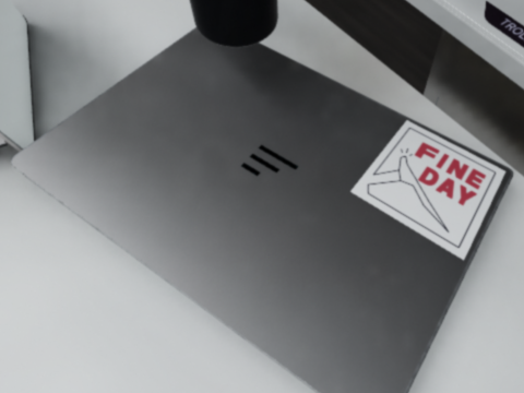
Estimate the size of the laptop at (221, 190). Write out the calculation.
Actual span ≈ 32.0 cm
Opposite edges: (71, 115), (450, 305)
Span in the image = √((450 − 71)² + (305 − 115)²) = 424 px
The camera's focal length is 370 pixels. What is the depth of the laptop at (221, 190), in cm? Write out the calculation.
Distance from the camera = focal length × actual span / span in the image = 370 × 32.0 / 424 = 27.9 cm
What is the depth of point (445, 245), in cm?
26.1
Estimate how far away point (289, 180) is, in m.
0.281
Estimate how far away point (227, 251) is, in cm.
25.0
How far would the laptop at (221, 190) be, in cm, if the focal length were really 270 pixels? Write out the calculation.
Distance from the camera = focal length × actual span / span in the image = 270 × 32.0 / 424 = 20.4 cm
